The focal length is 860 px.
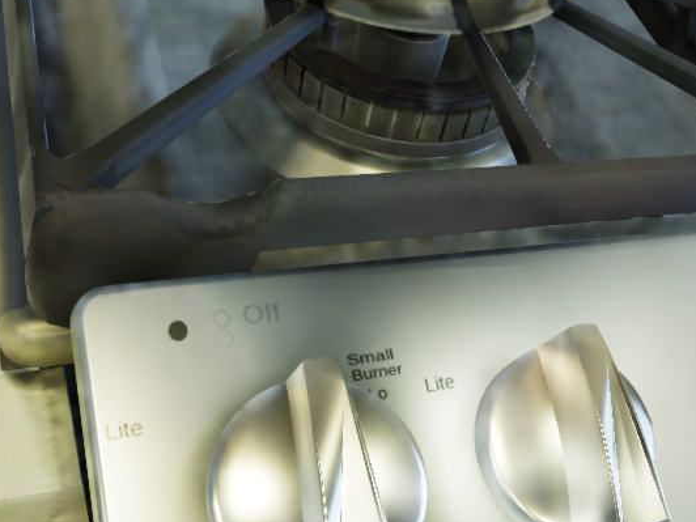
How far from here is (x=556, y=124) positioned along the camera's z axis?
1.330 feet

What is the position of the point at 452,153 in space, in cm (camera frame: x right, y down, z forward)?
(4.4, -4.4, 35.7)

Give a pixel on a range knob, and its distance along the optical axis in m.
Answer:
(601, 452), 0.197 m

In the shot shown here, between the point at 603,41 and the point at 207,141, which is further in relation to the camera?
the point at 207,141

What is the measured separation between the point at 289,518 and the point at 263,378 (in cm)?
3.9

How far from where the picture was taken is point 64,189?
8.74 inches

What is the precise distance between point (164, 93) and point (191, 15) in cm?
5.8

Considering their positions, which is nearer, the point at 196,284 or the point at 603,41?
the point at 196,284

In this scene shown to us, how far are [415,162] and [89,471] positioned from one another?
0.637 feet

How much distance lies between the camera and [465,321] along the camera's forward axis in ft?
0.782

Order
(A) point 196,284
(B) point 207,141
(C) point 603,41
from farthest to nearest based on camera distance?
(B) point 207,141 → (C) point 603,41 → (A) point 196,284

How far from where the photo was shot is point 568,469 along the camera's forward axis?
21.2 cm

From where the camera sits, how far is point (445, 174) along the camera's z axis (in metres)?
0.247

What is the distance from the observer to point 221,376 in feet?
0.714

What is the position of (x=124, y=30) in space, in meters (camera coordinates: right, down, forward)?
(-0.093, -0.097, 0.388)

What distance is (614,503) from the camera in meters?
0.192

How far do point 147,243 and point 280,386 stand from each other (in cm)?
5.0

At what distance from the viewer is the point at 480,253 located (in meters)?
0.247
